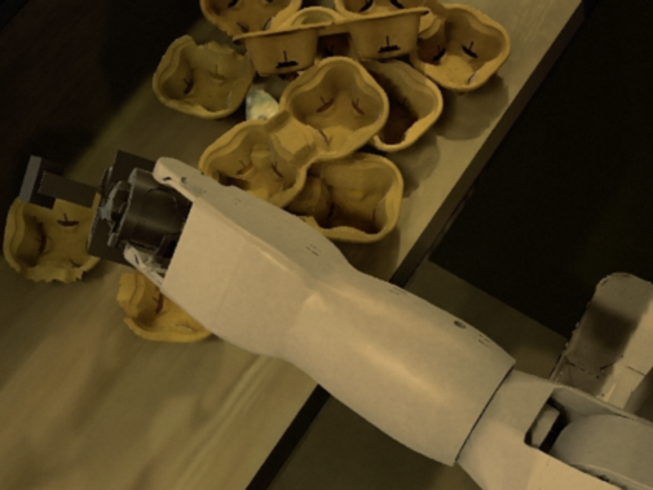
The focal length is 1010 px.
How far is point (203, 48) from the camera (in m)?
1.181
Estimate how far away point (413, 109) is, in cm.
117.2
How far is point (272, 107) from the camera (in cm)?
115.8
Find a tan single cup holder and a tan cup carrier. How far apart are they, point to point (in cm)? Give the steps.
Tan single cup holder: pixel (194, 88), depth ≈ 119.4 cm
Tan cup carrier: pixel (338, 87), depth ≈ 112.6 cm
Gap in the image plane ≈ 17.1 cm
Depth gap = 119.4 - 112.6 = 6.8 cm
Distance = sqrt(gap in the image plane^2 + depth gap^2) = sqrt(17.1^2 + 6.8^2) = 18.4 cm
